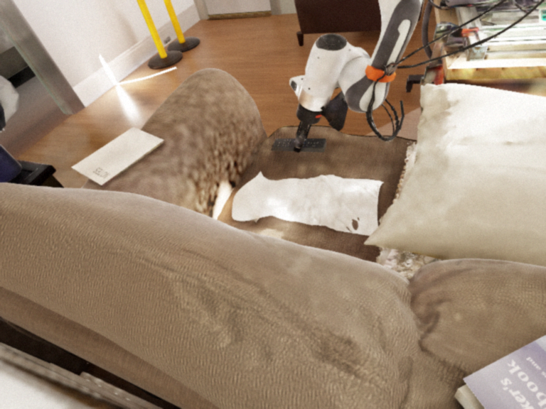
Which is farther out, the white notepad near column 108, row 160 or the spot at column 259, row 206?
the spot at column 259, row 206
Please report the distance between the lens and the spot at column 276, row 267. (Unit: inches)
15 inches
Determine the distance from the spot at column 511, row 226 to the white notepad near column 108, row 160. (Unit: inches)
33 inches
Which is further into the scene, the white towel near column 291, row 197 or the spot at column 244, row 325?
the white towel near column 291, row 197
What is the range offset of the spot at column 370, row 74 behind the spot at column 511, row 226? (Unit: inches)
9 inches
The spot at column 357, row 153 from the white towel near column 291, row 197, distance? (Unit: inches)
10 inches
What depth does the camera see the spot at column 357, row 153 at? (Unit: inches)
40 inches
